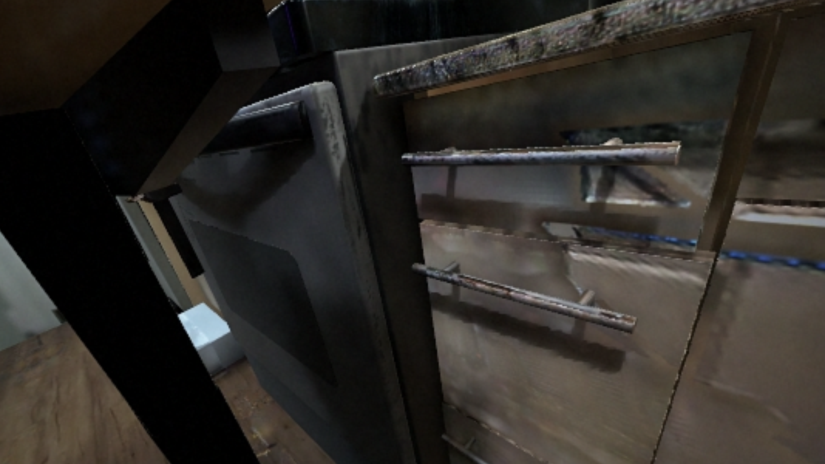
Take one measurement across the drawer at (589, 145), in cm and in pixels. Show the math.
Actual size: about 12.5 cm
Edges: (573, 66), (609, 242)
Size in the image = sqrt((609 - 573)^2 + (242 - 66)^2) = 180 px
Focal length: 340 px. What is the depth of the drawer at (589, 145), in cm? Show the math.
Distance from the camera = focal length * actual size / size in the image = 340 * 12.5 / 180 = 23.6 cm
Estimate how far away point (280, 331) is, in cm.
66.2
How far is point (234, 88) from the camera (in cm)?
10.8
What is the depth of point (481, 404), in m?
0.453
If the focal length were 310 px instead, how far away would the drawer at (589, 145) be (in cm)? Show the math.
Distance from the camera = focal length * actual size / size in the image = 310 * 12.5 / 180 = 21.5 cm
